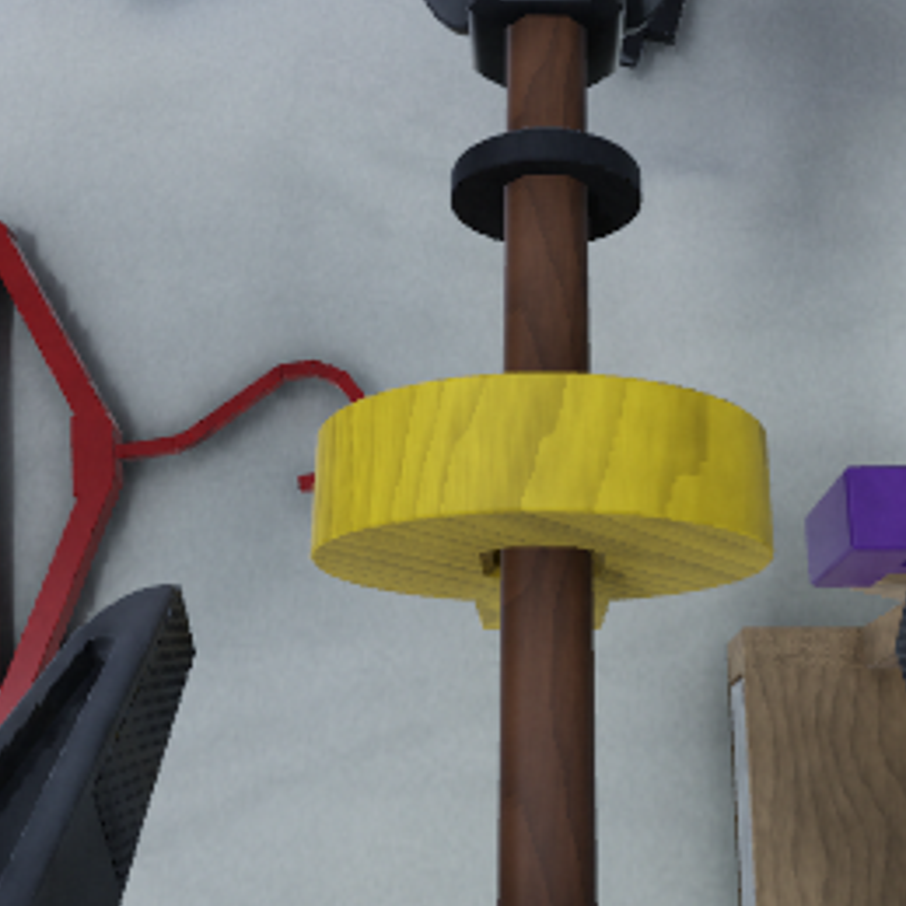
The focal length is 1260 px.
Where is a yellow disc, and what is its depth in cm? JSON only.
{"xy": [418, 508], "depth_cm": 12.2}
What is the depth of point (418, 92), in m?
0.482
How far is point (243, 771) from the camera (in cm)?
39.6
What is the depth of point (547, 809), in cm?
12.6
